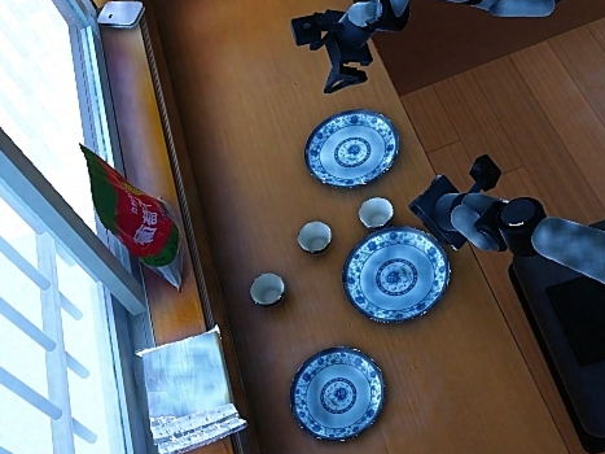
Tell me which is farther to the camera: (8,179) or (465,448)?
(465,448)

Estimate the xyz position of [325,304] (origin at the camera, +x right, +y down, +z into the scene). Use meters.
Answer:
(0.039, 0.129, 1.406)

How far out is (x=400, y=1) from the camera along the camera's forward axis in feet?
4.140

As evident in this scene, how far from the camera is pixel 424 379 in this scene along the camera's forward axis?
1.294 m

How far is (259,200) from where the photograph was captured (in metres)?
1.555

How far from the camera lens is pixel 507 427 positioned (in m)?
1.225

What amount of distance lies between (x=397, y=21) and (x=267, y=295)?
0.506 metres

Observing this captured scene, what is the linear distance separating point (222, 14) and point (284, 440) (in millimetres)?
989

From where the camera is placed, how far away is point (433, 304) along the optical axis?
4.366ft

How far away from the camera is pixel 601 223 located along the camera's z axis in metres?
1.970

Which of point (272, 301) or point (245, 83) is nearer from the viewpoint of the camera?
point (272, 301)

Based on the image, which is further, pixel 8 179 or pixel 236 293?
pixel 236 293

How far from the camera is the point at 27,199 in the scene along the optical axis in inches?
42.76

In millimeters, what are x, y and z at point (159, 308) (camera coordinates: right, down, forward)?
(-234, 133, 1372)

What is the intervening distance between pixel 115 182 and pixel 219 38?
60.2cm

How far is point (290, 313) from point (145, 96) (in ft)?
1.798

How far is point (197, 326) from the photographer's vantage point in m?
1.335
